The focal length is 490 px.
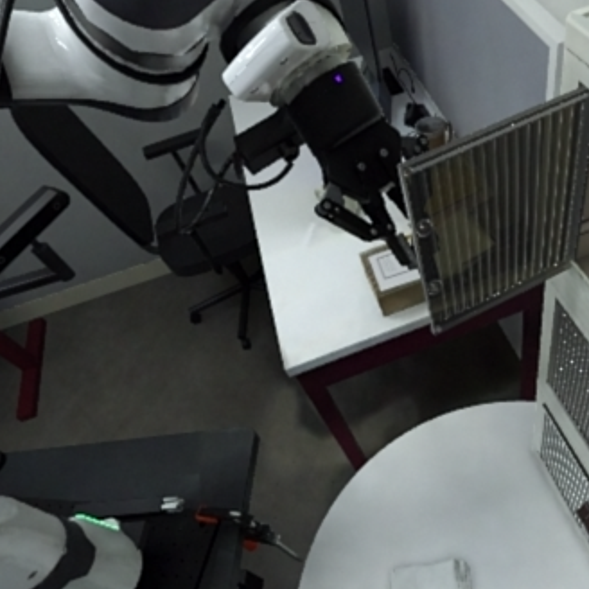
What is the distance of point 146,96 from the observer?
52.2cm

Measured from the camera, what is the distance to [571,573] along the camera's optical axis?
2.454 feet

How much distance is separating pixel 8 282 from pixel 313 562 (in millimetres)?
735

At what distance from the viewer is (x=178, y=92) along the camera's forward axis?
530 millimetres

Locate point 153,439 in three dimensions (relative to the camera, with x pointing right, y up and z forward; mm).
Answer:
(-258, -305, 1067)

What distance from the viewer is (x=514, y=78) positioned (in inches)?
45.99

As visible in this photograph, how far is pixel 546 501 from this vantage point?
862 millimetres

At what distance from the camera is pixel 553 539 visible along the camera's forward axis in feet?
2.639

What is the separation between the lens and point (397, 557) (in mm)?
906

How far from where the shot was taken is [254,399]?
7.592ft

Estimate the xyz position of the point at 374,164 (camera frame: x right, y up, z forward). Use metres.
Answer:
(0.085, 0.112, 0.494)

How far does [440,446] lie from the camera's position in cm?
104.6

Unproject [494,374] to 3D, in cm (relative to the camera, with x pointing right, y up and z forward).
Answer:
(85.9, -33.5, 194.5)
